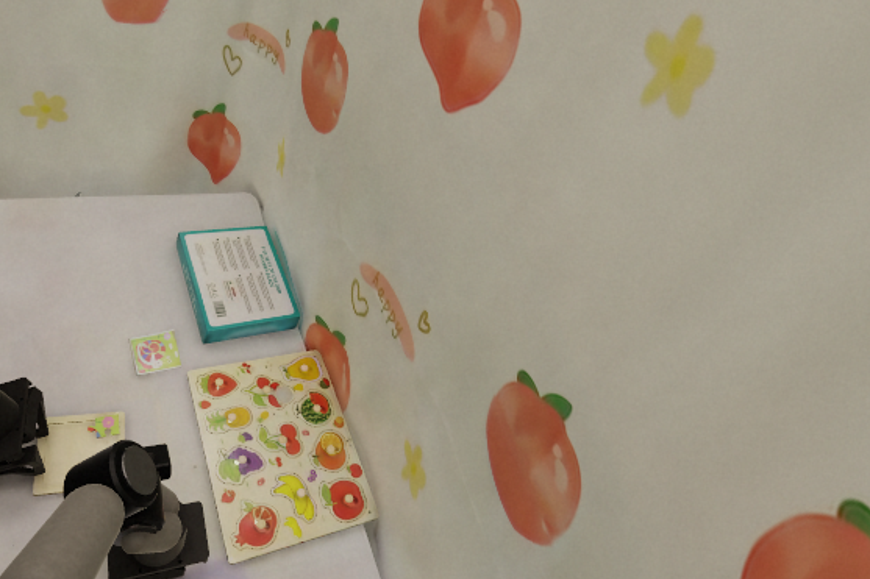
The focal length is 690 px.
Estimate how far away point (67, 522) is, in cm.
53.5
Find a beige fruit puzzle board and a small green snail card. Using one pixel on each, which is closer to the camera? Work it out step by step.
Beige fruit puzzle board: at (235, 493), depth ≈ 92.1 cm
Small green snail card: at (155, 347), depth ≈ 104.9 cm
Comparison: 92.1 < 104.9
Closer to the camera: beige fruit puzzle board
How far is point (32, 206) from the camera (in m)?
1.176
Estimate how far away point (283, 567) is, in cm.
87.9
